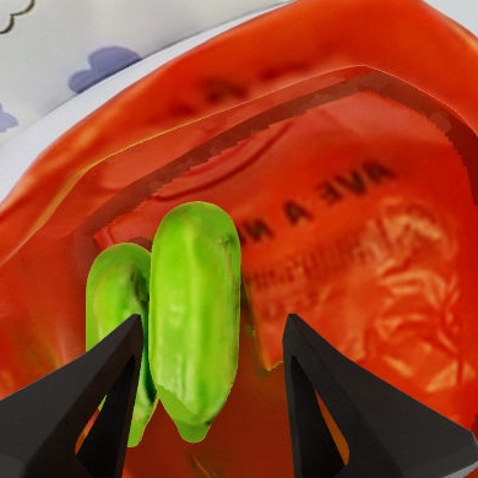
- I want to know how far the green elongated vegetable at pixel (185, 359) is from the camera. Tell me briefly.
- The camera is separated from the green elongated vegetable at pixel (185, 359) by 5.1 inches.
- Find the true width of the green elongated vegetable at pixel (185, 359). Tell me briefly.
- The real width of the green elongated vegetable at pixel (185, 359) is roughly 1.6 inches.
